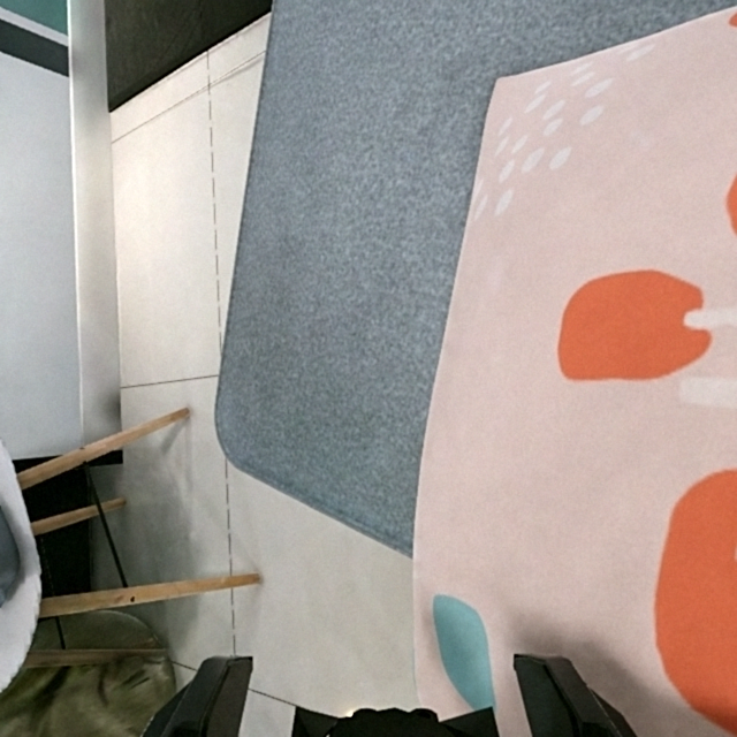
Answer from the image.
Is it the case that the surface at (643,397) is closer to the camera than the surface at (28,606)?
Yes.

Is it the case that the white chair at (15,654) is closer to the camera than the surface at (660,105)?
No.

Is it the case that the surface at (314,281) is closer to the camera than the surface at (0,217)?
Yes.

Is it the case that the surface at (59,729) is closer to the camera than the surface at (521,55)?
No.

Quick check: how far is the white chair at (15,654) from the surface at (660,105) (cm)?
97.8 cm.

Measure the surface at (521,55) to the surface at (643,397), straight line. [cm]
33.7 cm.

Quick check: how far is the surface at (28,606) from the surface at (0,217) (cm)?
86.2 cm.

